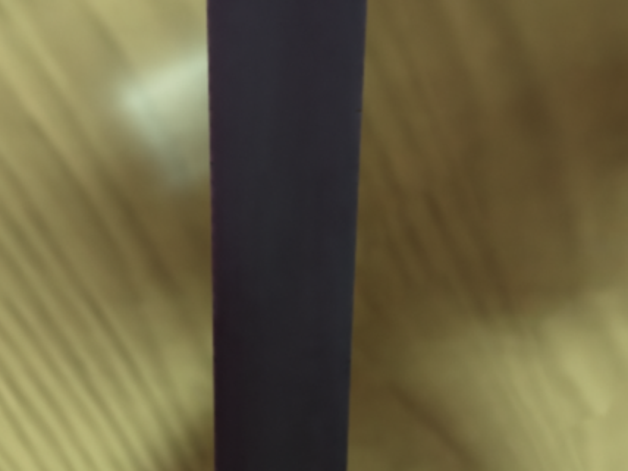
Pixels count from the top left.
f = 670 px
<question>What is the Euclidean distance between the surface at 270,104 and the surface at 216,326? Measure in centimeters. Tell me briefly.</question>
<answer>The surface at 216,326 lies at a distance from the surface at 270,104 of about 2.2cm.</answer>
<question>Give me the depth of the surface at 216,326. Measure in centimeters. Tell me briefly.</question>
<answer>Looking through the camera, the surface at 216,326 is about 6.6cm away.</answer>
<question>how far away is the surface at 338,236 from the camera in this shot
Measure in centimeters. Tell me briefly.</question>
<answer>Looking through the camera, the surface at 338,236 is about 6.4cm away.</answer>
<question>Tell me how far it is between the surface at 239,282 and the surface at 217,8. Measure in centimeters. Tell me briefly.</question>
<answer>The distance separating the surface at 239,282 and the surface at 217,8 is roughly 2.5cm.</answer>
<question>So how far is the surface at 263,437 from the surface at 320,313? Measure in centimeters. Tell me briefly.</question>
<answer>As the crow flies, the surface at 263,437 to the surface at 320,313 is 1.4cm.</answer>
